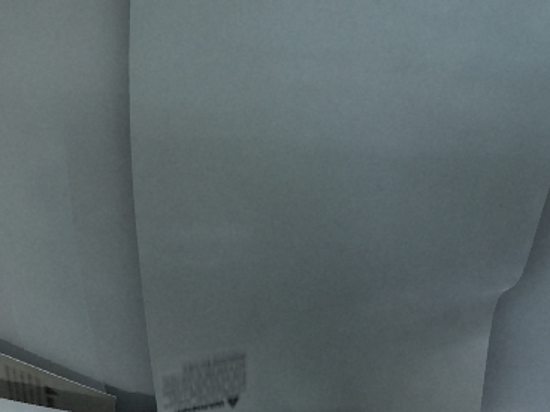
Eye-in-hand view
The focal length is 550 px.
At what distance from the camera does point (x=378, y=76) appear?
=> Its depth is about 9.4 centimeters.
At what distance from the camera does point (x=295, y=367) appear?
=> Its depth is about 13.2 centimeters.
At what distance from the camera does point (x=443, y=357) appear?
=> Its depth is about 12.5 centimeters.
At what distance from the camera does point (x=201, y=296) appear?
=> Its depth is about 12.8 centimeters.
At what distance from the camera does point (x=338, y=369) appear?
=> Its depth is about 13.0 centimeters.
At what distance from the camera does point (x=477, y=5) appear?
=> Its depth is about 8.1 centimeters.
